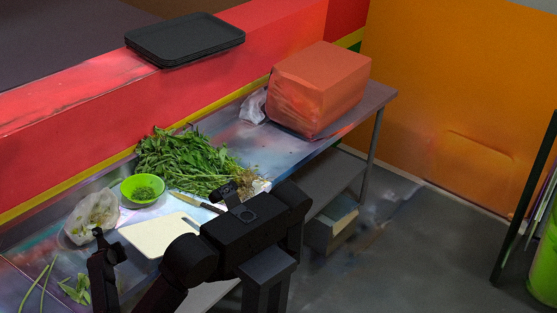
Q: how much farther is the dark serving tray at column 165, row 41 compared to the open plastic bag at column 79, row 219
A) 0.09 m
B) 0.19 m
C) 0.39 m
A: C)
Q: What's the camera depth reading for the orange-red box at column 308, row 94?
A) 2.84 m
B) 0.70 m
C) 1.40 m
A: A)
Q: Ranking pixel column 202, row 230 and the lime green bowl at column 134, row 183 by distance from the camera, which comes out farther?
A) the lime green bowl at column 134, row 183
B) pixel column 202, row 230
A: A)
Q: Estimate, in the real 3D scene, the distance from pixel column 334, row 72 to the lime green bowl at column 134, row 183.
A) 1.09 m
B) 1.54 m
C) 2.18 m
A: A)
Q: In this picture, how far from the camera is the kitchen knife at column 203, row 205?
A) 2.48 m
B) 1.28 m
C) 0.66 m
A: A)
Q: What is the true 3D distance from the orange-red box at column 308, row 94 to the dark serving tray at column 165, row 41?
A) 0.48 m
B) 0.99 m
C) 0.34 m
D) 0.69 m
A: D)
